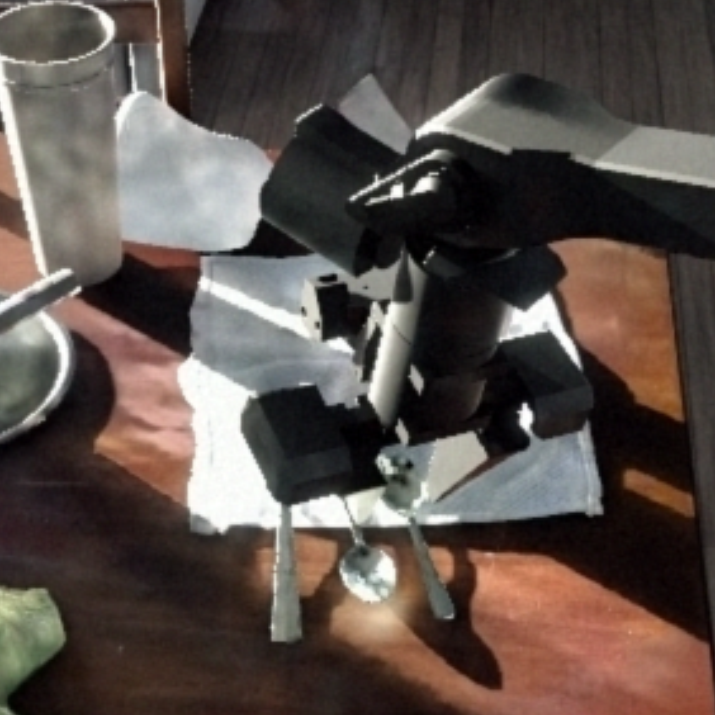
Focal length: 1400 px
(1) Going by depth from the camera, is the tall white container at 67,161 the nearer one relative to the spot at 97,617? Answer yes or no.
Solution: No.
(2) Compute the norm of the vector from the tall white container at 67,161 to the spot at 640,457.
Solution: 18.1 in.
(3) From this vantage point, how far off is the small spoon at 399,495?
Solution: 36.7 in.
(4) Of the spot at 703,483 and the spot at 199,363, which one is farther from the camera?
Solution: The spot at 703,483.
